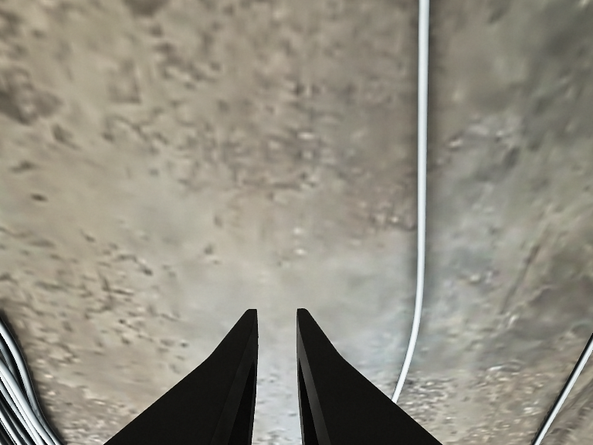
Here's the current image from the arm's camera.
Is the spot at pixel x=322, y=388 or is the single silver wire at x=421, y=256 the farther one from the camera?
single silver wire at x=421, y=256

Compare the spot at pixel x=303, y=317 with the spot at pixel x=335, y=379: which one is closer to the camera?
spot at pixel x=335, y=379

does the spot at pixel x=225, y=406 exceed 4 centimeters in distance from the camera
Yes.

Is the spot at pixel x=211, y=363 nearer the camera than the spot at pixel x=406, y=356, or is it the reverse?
spot at pixel x=211, y=363

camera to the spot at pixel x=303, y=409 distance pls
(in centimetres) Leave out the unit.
9.2

